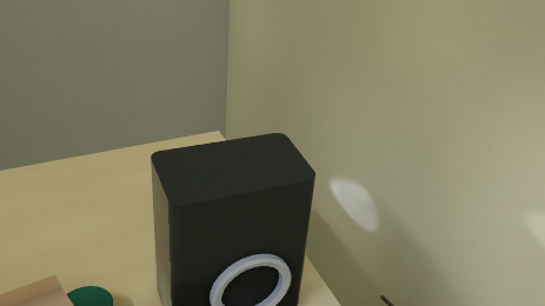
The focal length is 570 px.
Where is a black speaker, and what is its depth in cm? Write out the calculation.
Position in the image: (204, 258)
Opposite edges: (155, 241), (308, 233)
Size in the image = sqrt((308 - 155)**2 + (241 - 233)**2) = 153 px
Actual size ~ 17.2 cm
Distance from the camera = focal length * actual size / size in the image = 570 * 17.2 / 153 = 64.1 cm
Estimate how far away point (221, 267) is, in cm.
62.4
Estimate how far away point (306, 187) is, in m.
0.62
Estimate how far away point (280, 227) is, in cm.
63.5
